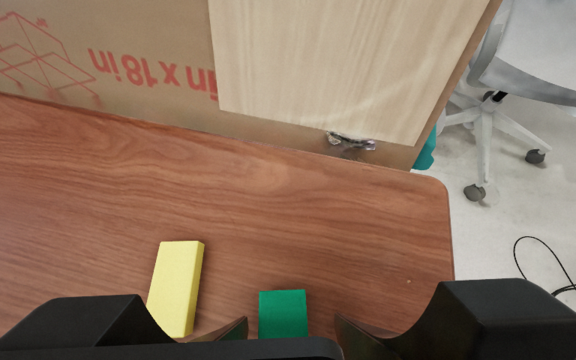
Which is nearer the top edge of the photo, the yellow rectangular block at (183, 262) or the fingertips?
the yellow rectangular block at (183, 262)
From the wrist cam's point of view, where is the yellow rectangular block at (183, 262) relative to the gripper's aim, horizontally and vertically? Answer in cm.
7.6cm to the left, 2.1cm up
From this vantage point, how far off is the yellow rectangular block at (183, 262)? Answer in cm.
approx. 16.2cm
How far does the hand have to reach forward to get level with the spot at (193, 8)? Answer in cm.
approx. 14.4cm
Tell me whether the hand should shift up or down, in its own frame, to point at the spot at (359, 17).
up
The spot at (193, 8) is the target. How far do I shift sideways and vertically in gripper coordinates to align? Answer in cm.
8.5cm to the left, 21.0cm up
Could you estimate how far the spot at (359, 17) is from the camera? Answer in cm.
approx. 18.0cm
